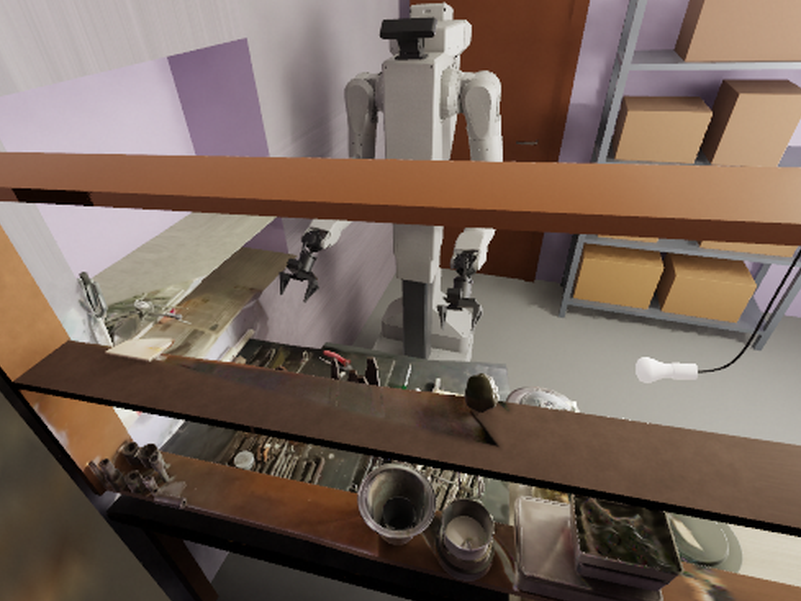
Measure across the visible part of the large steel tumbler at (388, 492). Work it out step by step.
Actual size ≈ 15.9 cm
Opposite edges: (368, 473), (424, 528)
Apparent size = √((424 - 368)² + (528 - 473)²) = 78 px
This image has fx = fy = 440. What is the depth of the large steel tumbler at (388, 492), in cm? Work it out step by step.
Distance from the camera = focal length · actual size / apparent size = 440 · 15.9 / 78 = 89.7 cm
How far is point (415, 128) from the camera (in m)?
1.520
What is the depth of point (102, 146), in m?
1.388
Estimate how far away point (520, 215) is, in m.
0.442
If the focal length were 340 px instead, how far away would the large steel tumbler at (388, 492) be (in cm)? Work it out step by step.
Distance from the camera = focal length · actual size / apparent size = 340 · 15.9 / 78 = 69.3 cm
